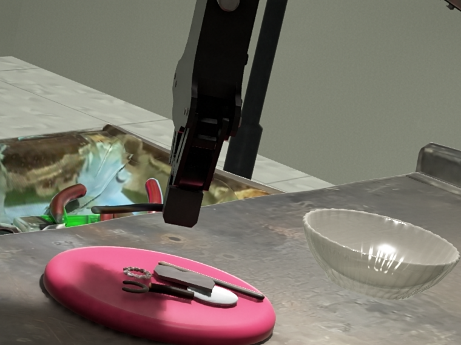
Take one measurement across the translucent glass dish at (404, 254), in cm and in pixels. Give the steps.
True size ≈ 8.4 cm
Edge pixels: (305, 236), (446, 275)
Size in pixels = √((446 − 305)² + (275 − 236)²) = 146 px
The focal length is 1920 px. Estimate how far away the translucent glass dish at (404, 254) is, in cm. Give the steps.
Depth = focal length × true size ÷ size in pixels = 1920 × 8.4 ÷ 146 = 110.5 cm
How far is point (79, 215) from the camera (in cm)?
141.4
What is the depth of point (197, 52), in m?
0.936
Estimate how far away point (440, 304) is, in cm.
112.2
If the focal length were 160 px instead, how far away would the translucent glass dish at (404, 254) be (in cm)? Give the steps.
Depth = focal length × true size ÷ size in pixels = 160 × 8.4 ÷ 146 = 9.2 cm
